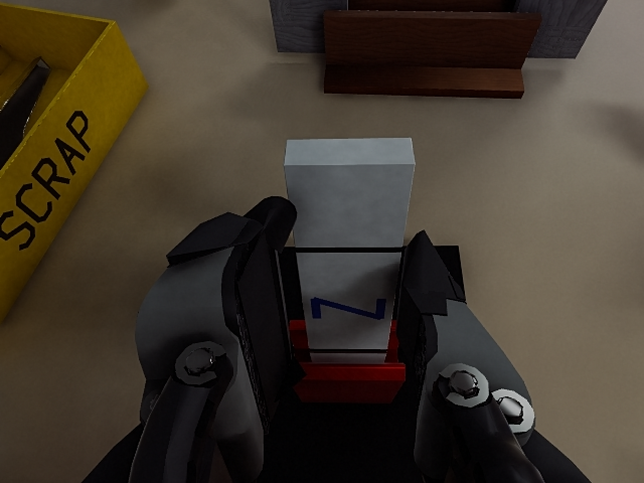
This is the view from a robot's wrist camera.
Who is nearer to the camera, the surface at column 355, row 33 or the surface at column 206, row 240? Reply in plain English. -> When the surface at column 355, row 33 and the surface at column 206, row 240 are compared by distance to the camera, the closer is the surface at column 206, row 240.
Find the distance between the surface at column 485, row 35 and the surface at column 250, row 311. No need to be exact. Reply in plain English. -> Going straight from the surface at column 485, row 35 to the surface at column 250, row 311 covers 31 centimetres.
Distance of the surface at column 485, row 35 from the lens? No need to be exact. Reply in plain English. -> The surface at column 485, row 35 sits 32 centimetres from the camera.
